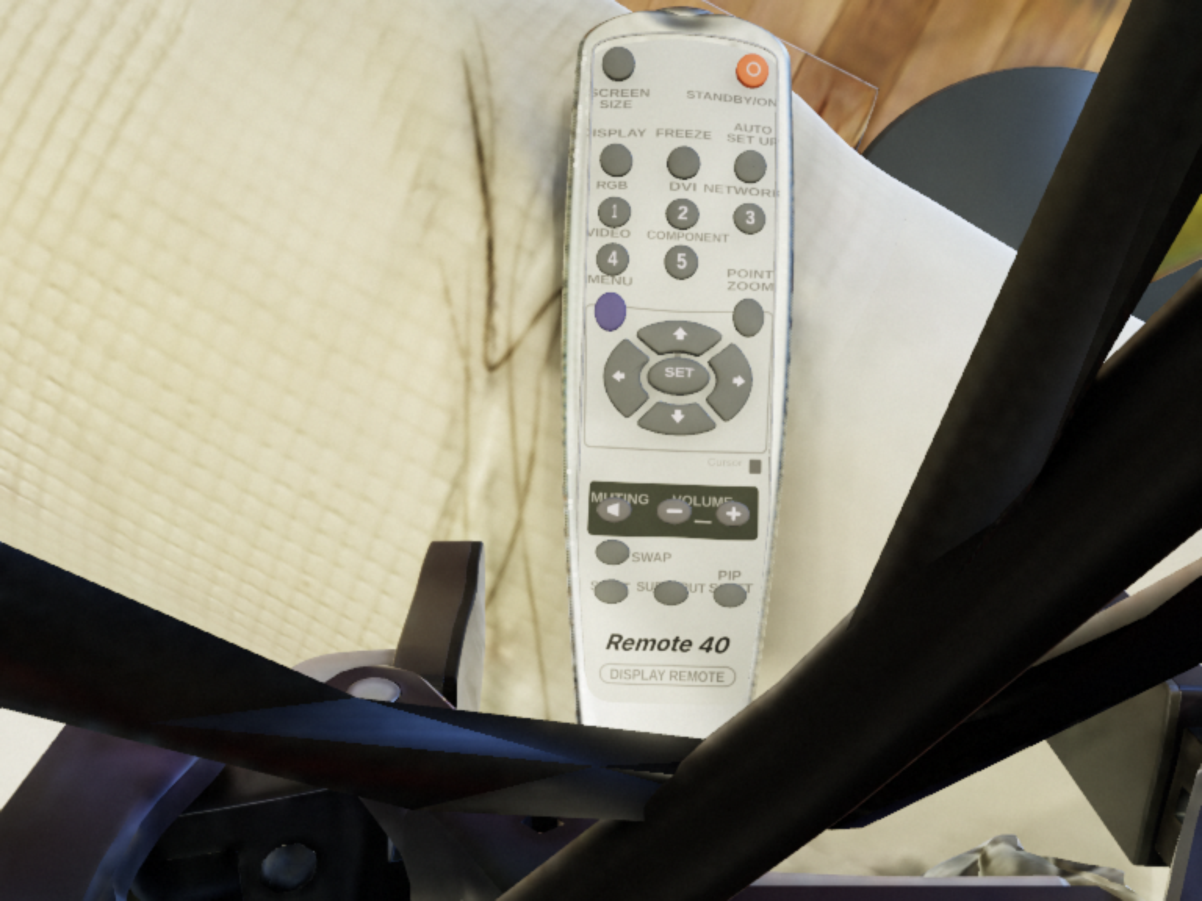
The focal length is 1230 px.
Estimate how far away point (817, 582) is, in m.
0.270
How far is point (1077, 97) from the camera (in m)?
0.957
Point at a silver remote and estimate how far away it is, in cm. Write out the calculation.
Location: (658, 329)
Endpoints: (560, 369), (790, 374)
Apparent span = √((790 - 560)² + (374 - 369)²) = 230 px
True span ≈ 4.7 cm
Distance from the camera = focal length × true span / apparent span = 1230 × 4.7 / 230 = 25.1 cm
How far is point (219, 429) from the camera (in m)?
0.276
